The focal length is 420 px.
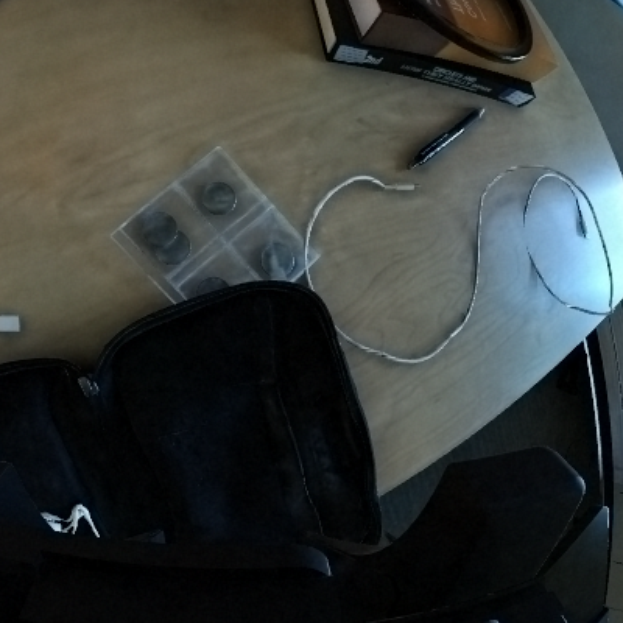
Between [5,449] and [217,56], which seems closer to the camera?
[5,449]

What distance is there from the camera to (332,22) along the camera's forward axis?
295mm

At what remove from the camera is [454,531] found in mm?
50

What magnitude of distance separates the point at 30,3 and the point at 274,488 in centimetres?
43.4

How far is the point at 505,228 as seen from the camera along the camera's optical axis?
14.99 inches

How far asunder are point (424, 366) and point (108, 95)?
323mm

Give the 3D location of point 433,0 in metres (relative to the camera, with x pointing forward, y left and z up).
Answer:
(0.286, -0.121, 0.263)

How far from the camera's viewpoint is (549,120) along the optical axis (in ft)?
1.438

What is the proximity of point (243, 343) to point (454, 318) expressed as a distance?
18.7cm

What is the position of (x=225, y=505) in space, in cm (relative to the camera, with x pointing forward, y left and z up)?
(24.9, 5.2, -12.7)

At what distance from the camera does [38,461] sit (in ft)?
0.671

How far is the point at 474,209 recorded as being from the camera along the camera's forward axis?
366 millimetres

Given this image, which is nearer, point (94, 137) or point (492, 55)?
point (94, 137)

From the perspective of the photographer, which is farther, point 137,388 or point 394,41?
point 394,41

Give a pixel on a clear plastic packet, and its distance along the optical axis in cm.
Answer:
(237,246), 27.7 cm

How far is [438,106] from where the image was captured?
1.193ft

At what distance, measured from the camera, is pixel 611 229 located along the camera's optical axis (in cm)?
47.2

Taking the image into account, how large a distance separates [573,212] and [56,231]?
534 mm
